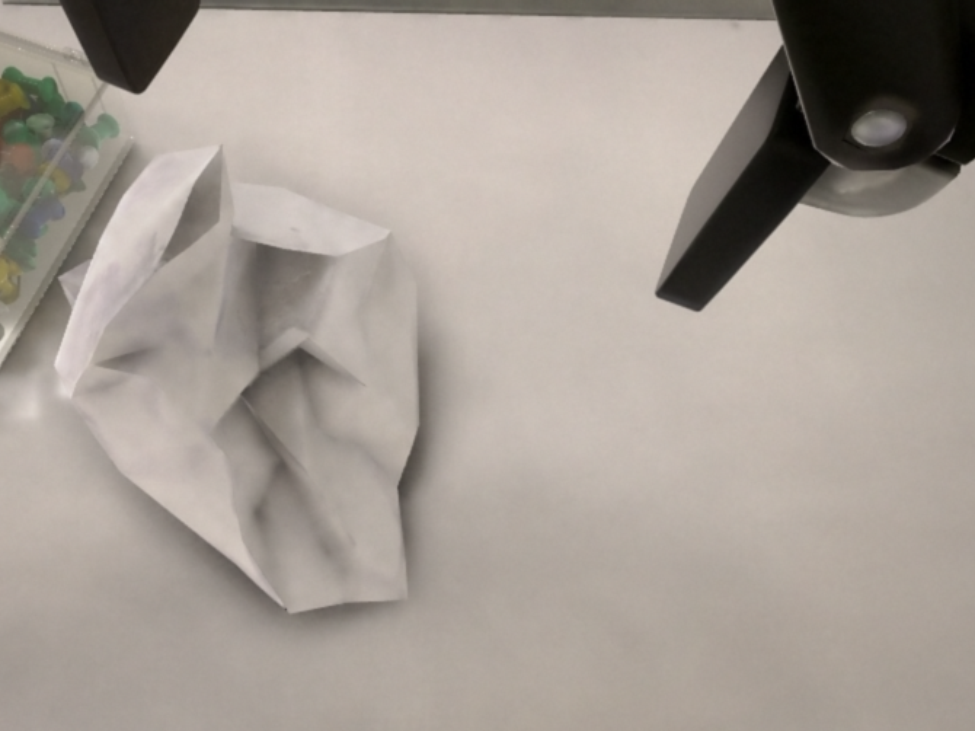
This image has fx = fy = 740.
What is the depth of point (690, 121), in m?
0.269
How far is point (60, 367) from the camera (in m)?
0.162
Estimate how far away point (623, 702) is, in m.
0.191
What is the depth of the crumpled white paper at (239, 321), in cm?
18.4
